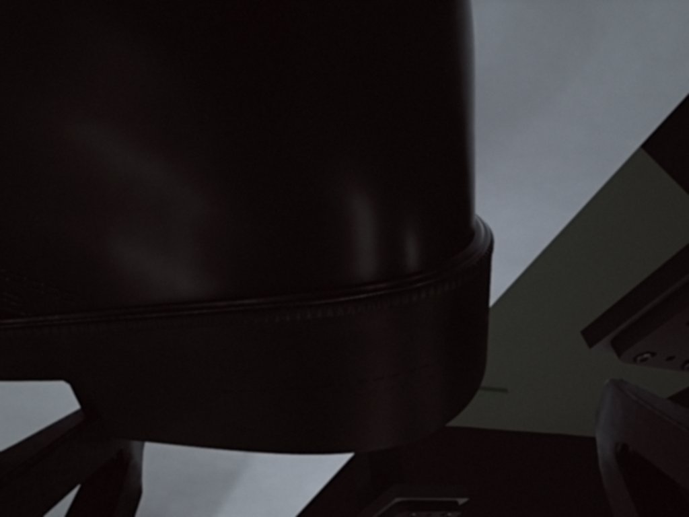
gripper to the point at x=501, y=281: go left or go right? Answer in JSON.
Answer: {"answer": "right"}
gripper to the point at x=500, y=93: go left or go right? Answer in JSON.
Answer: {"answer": "right"}
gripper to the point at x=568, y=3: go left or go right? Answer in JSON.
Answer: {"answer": "right"}
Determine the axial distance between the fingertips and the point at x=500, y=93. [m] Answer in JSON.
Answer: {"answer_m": 0.094}
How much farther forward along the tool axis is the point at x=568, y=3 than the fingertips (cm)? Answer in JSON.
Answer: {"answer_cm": 8.6}
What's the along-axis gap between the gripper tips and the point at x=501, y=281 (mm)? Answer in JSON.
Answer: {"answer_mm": 132}
